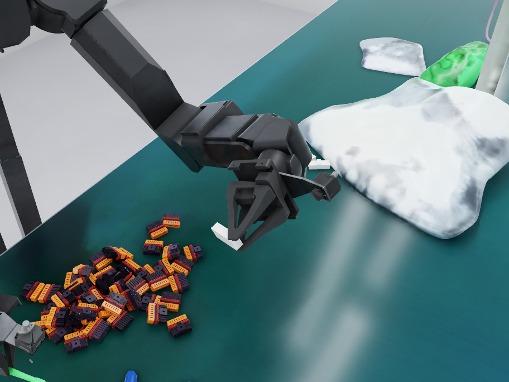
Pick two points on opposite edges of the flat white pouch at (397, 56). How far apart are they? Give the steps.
Real size ≈ 19.0 cm
Opposite edges: (362, 51), (424, 60)
Apparent size = √((424 − 362)² + (60 − 51)²) = 63 px
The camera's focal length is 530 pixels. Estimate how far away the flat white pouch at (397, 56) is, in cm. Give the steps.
Distance = focal length × real size ÷ apparent size = 530 × 19.0 ÷ 63 = 159.8 cm
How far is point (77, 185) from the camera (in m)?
2.460
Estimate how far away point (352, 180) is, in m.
1.152
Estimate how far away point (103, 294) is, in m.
0.905
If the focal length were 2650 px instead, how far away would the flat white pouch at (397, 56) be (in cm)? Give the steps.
Distance = focal length × real size ÷ apparent size = 2650 × 19.0 ÷ 63 = 799.2 cm
